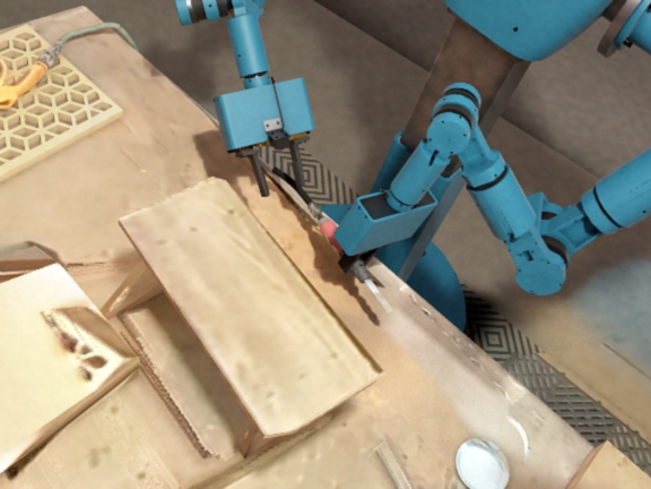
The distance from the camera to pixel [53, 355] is 105.4 centimeters.
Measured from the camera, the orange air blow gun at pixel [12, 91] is 131.7 centimeters away.
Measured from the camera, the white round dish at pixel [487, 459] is 117.7 centimeters away.
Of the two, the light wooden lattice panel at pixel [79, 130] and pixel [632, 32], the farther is the light wooden lattice panel at pixel [79, 130].
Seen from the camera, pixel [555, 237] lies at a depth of 115.9 centimeters.
